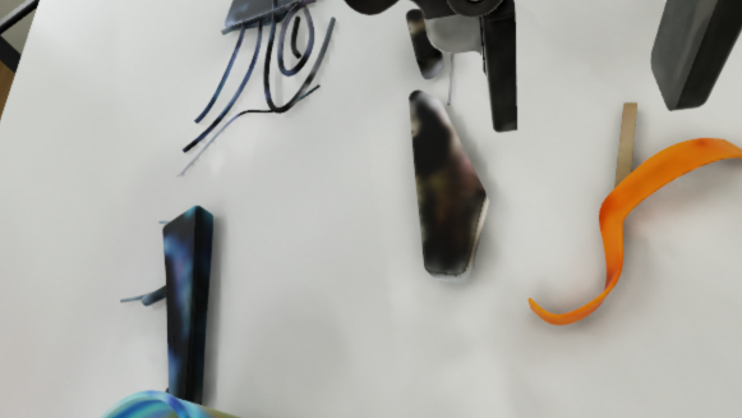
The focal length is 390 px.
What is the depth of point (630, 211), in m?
0.201
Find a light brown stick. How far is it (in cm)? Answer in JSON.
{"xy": [628, 108], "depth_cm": 23.1}
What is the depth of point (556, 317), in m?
0.184
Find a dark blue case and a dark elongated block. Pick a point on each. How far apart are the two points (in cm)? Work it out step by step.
Dark blue case: at (183, 335), depth ≈ 26.7 cm
Dark elongated block: at (433, 139), depth ≈ 26.6 cm
Gap in the image plane ≈ 21.6 cm
Depth gap = 26.7 - 26.6 = 0.1 cm
Straight-line distance = sqrt(gap in the image plane^2 + depth gap^2) = sqrt(21.6^2 + 0.1^2) = 21.6 cm
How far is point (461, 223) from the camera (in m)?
0.228
